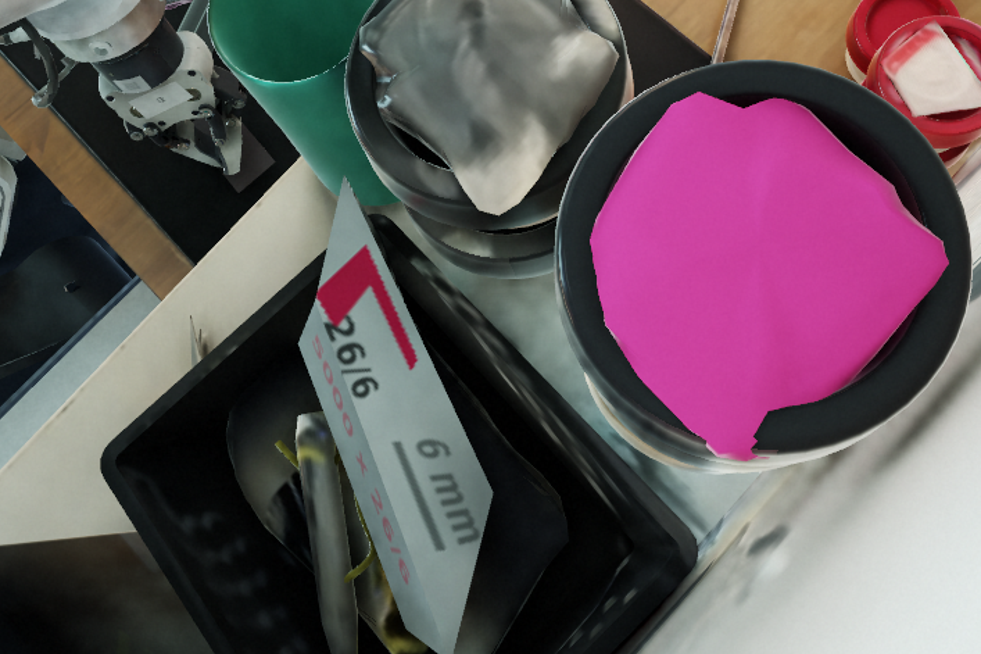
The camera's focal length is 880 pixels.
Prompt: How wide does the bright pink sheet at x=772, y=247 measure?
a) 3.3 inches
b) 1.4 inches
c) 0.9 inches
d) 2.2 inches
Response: d) 2.2 inches

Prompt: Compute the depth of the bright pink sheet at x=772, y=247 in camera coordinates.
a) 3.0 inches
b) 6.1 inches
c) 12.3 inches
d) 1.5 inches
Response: b) 6.1 inches

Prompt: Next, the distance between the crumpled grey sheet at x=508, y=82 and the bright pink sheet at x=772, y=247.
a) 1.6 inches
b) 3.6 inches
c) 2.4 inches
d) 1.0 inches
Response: b) 3.6 inches

